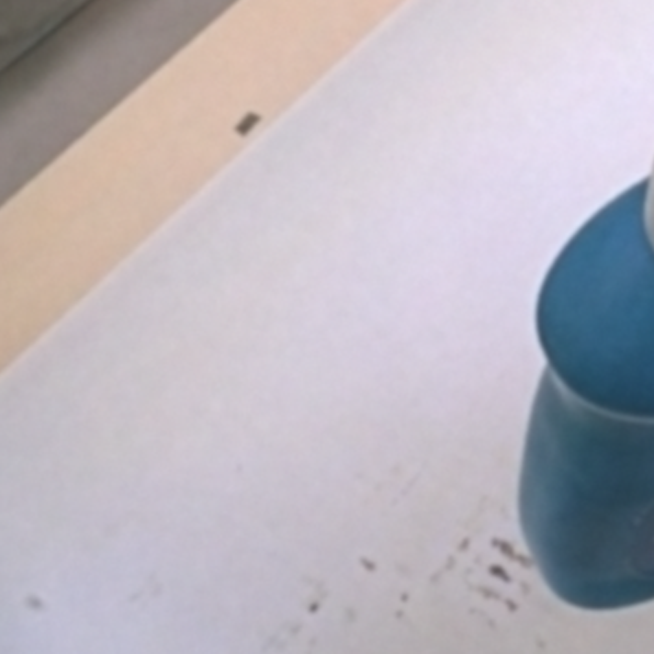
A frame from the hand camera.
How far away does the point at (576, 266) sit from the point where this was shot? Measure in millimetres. About 206 mm.
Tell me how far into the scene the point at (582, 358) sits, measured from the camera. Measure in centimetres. About 20.2 cm.
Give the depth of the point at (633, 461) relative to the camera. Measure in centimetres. About 22.8 cm.
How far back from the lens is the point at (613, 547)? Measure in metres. About 0.270 m.
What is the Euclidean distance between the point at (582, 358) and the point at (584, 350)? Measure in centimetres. About 0.2 cm.
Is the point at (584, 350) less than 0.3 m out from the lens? Yep.
